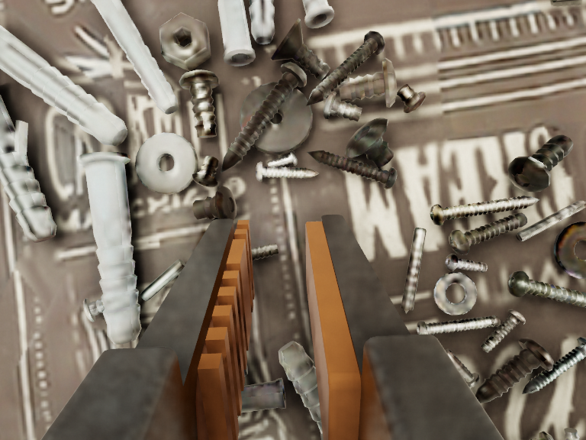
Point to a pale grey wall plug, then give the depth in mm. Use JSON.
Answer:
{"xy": [258, 12], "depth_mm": 82}

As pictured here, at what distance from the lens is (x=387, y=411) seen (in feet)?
0.086

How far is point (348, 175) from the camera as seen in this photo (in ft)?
0.282

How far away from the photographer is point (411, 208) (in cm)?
8.6

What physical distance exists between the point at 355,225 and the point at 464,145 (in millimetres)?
31

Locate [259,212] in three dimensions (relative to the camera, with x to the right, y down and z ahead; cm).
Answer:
(-0.8, -0.2, 8.5)

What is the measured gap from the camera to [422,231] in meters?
0.083

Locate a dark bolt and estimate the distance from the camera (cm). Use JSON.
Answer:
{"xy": [375, 152], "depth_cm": 8.0}

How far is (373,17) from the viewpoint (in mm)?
88

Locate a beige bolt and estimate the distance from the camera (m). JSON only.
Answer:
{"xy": [367, 89], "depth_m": 0.081}

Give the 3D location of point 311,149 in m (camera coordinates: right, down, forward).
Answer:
(0.004, -0.016, 0.086)

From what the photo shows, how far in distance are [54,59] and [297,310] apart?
81 mm

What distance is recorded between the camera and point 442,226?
8.6 centimetres

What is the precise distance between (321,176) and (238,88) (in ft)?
0.093

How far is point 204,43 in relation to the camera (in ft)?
0.270

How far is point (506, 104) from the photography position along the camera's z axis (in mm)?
87

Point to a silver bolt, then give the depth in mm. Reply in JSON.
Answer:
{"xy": [477, 322], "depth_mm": 81}

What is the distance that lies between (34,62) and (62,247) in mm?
40
